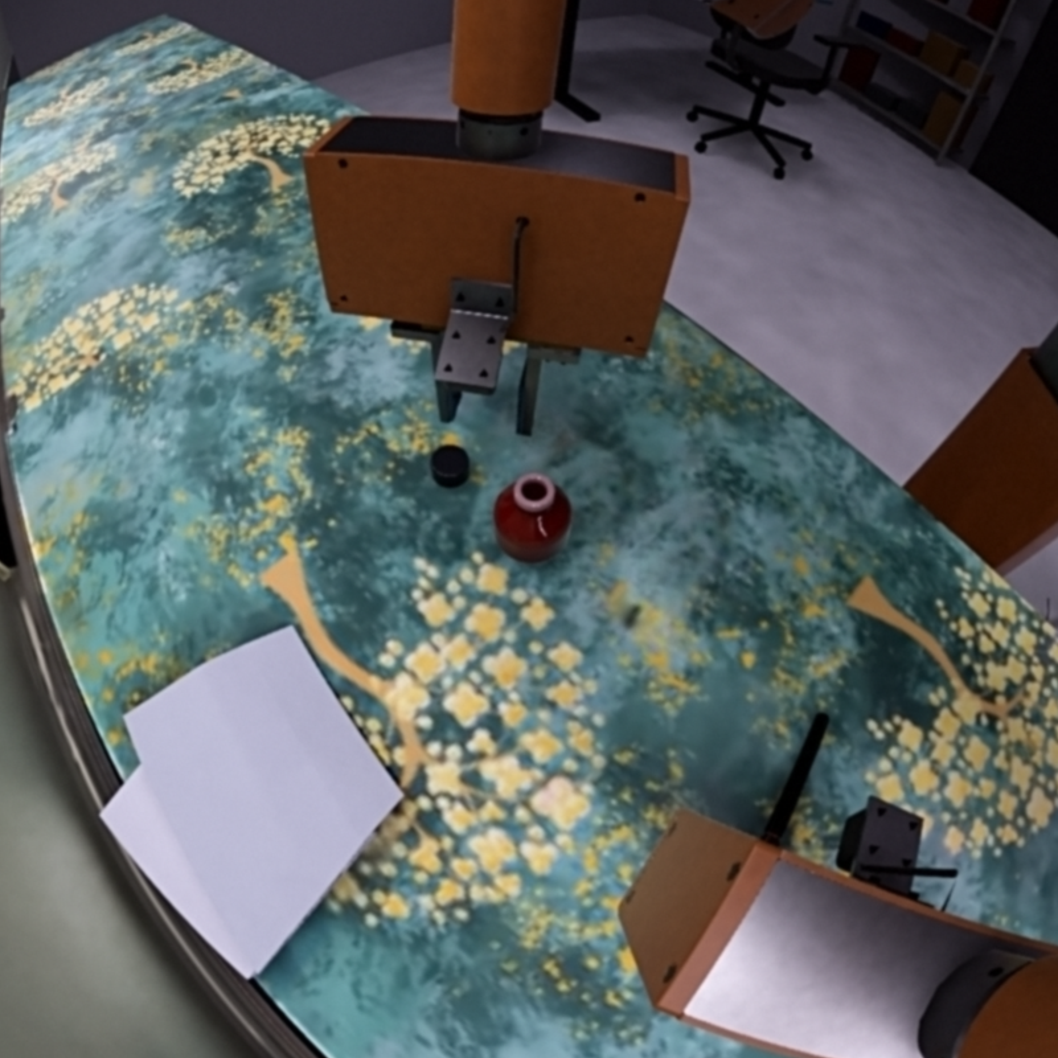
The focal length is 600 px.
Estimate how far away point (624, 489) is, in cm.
39.2
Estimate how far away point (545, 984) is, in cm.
22.0
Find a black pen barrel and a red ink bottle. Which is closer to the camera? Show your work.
Black pen barrel: pixel (790, 796), depth ≈ 28.2 cm
Red ink bottle: pixel (527, 536), depth ≈ 32.8 cm
Depths: 28.2 < 32.8
Closer: black pen barrel
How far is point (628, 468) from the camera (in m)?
0.402
